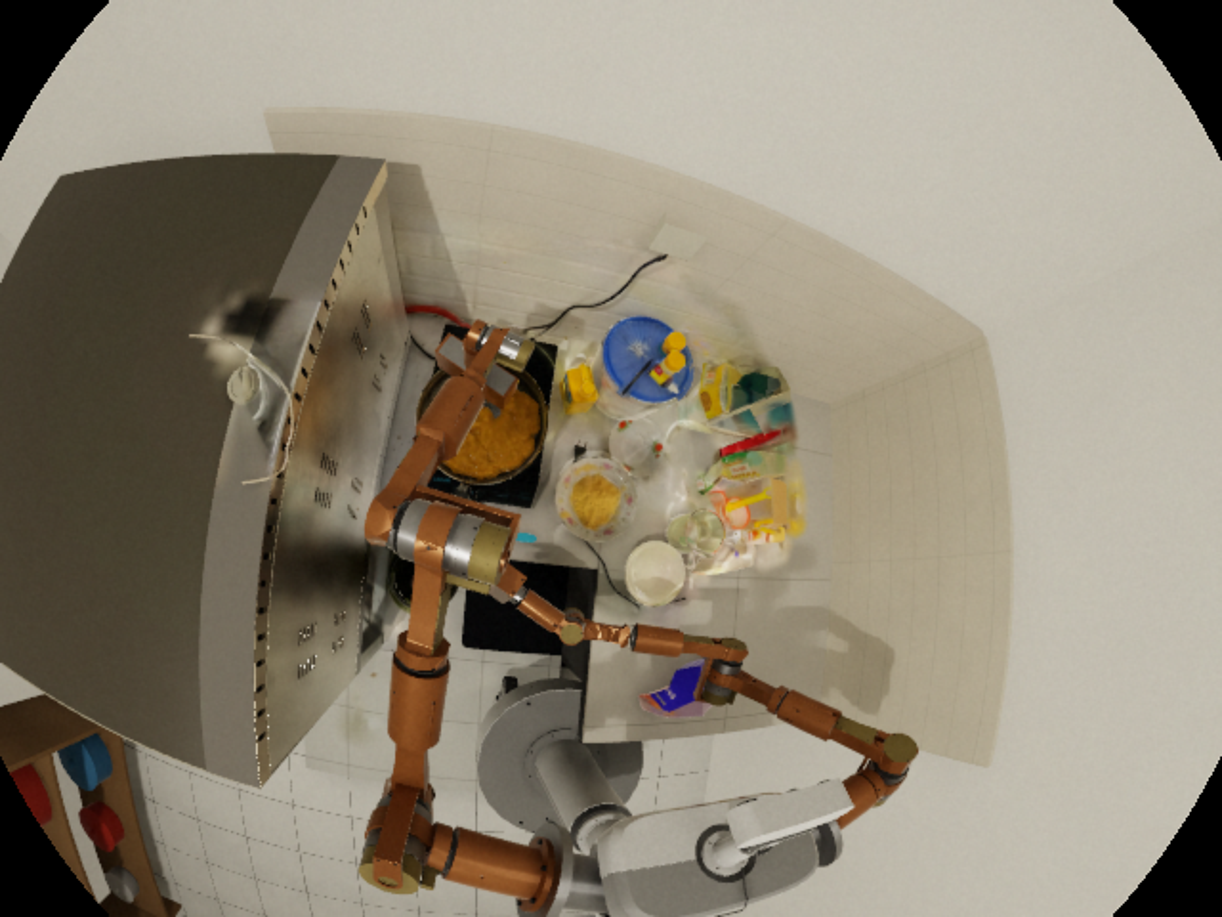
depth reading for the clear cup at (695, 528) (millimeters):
1198
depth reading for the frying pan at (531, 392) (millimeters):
975
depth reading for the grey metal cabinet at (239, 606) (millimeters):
360
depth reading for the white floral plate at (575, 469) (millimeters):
1112
